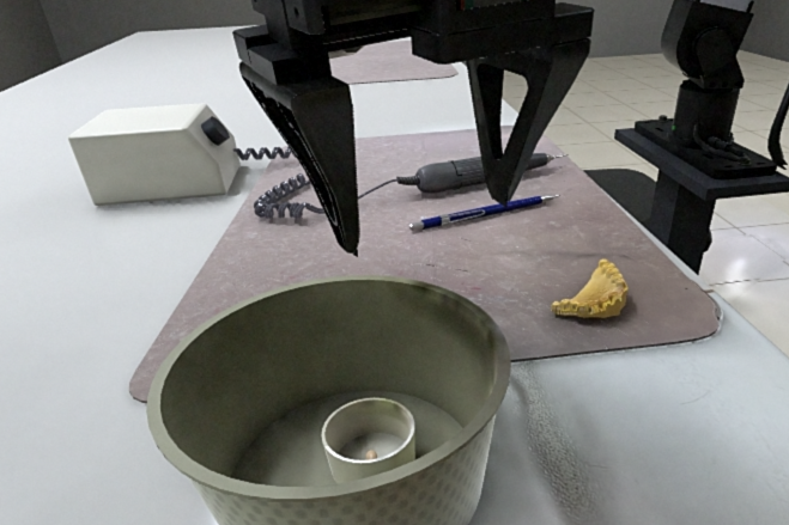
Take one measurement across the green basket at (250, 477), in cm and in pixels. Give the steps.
Real span ≈ 14.4 cm
Opposite edges: (215, 519), (487, 314)
Apparent span = √((487 - 215)² + (519 - 314)²) = 341 px
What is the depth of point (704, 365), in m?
0.355
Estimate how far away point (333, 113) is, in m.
0.182
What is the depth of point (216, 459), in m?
0.277
